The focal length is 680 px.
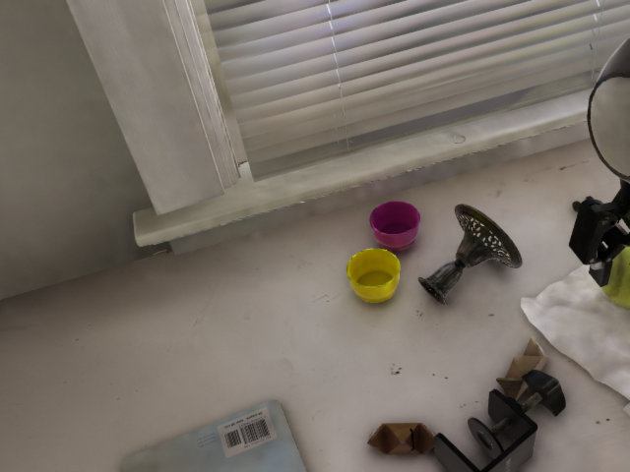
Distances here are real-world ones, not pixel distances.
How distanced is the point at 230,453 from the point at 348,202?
0.362 metres

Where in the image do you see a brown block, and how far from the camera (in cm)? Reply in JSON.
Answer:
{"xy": [538, 356], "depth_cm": 65.1}

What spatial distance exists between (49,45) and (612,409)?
0.633m

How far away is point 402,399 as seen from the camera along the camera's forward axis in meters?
0.664

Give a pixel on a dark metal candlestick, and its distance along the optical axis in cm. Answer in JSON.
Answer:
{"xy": [473, 251], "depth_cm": 72.2}

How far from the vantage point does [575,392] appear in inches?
25.28

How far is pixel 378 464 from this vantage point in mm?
620

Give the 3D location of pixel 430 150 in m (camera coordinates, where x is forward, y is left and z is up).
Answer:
(0.812, -0.138, 0.101)

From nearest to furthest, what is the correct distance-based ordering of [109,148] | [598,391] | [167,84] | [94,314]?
[598,391] → [167,84] → [109,148] → [94,314]

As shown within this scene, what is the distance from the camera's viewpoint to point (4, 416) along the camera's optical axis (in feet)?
2.365

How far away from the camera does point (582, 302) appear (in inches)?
27.82

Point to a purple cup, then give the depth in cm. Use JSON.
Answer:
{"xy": [392, 228], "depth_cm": 82.9}

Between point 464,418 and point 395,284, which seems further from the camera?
point 395,284

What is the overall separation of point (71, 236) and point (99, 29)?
27.5 cm

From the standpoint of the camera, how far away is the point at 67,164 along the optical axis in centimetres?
75.0

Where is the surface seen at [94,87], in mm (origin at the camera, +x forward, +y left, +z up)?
(700, 226, 153)

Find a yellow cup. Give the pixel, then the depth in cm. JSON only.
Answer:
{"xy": [367, 280], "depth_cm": 77.6}

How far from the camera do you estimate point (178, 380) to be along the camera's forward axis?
72.1 centimetres

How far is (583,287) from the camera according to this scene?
2.380ft

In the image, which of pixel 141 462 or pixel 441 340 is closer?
pixel 141 462

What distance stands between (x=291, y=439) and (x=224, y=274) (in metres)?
0.249
